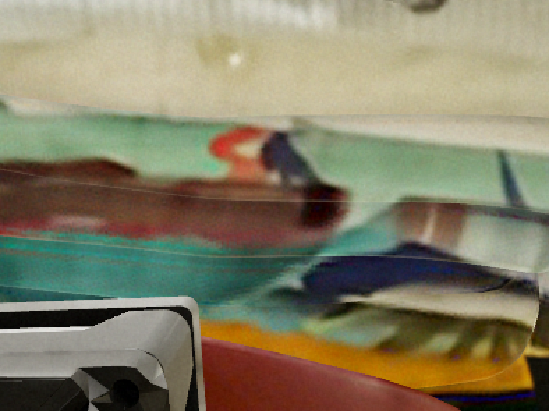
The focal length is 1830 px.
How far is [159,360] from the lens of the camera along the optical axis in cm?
13.0

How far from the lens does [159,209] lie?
41.1 cm

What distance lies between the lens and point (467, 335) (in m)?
0.445

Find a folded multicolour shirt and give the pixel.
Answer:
(232, 227)

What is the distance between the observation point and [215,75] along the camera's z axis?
38.5 cm

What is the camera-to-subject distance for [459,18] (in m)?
0.376

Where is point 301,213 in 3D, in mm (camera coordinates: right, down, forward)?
(6, 2, 410)

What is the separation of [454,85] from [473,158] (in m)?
0.017

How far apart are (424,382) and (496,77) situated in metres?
0.100

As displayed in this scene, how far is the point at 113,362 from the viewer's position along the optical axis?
0.126 meters

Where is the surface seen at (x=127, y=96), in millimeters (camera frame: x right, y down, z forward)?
(-31, -23, 393)

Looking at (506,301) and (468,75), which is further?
(506,301)

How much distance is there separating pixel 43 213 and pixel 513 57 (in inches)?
4.43

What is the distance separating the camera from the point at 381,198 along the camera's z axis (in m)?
0.403

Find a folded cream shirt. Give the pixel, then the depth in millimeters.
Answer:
(88,36), 383 millimeters

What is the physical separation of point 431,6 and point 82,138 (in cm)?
8.1

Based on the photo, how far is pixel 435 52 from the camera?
381 millimetres
